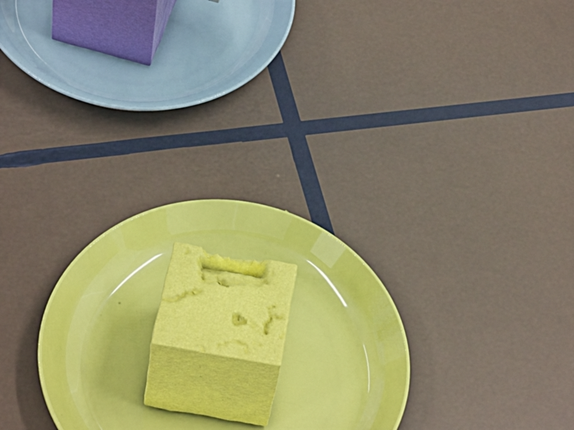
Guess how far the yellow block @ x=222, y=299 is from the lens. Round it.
75 centimetres.
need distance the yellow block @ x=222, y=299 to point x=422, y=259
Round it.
15 centimetres.
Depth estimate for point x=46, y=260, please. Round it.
82 centimetres.
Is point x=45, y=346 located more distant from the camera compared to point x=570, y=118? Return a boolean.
False
